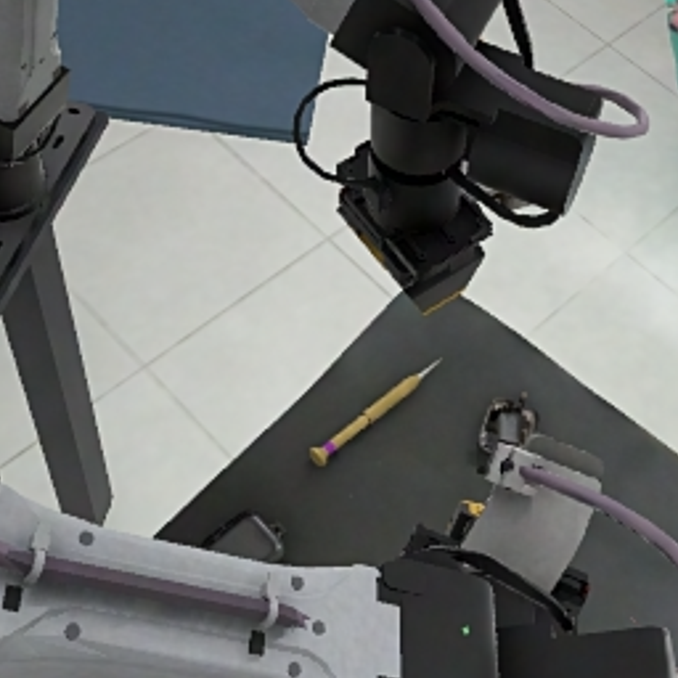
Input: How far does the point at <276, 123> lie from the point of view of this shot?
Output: In this image, the depth of the point at <276, 123> is roughly 71 inches.
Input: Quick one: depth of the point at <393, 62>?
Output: The scene depth at the point at <393, 62> is 24 inches.
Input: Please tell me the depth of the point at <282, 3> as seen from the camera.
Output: As far as I can tell, the point at <282, 3> is 76 inches from the camera.
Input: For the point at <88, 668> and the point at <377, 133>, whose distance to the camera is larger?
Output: Of the point at <88, 668> and the point at <377, 133>, the camera is farther from the point at <377, 133>.
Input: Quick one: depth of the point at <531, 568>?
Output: In camera coordinates, the point at <531, 568> has a depth of 26 inches.
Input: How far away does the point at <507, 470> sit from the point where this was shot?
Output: From where the picture was taken, the point at <507, 470> is about 25 inches away.
